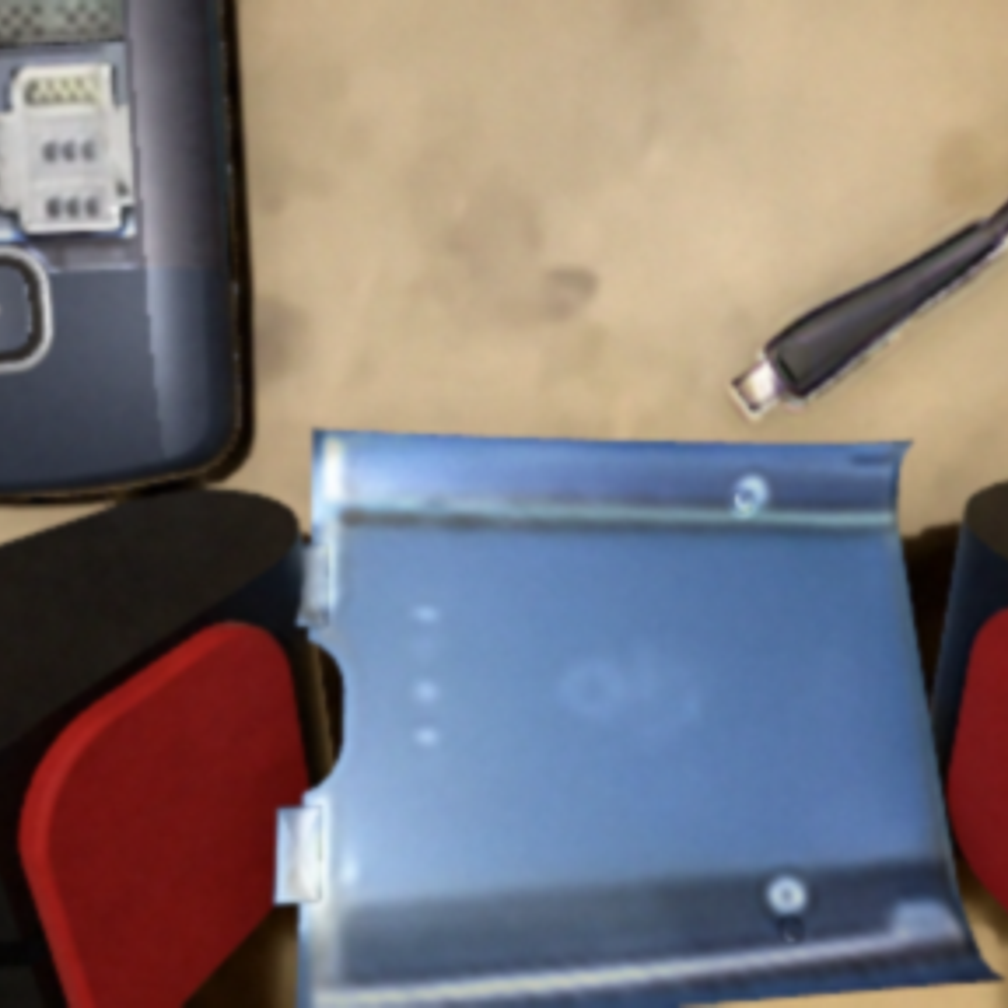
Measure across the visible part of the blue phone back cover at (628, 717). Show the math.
Actual size ≈ 6.5 cm
Edge pixels: (343, 717), (926, 717)
Apparent size = 926 - 343 = 583 px
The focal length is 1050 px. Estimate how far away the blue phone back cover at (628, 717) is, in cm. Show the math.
Distance = focal length × actual size / apparent size = 1050 × 6.5 / 583 = 11.7 cm
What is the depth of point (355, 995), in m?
0.098
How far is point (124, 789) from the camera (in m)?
0.088
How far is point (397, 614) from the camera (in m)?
0.113
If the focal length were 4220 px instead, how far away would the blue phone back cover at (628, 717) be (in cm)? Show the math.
Distance = focal length × actual size / apparent size = 4220 × 6.5 / 583 = 47.0 cm
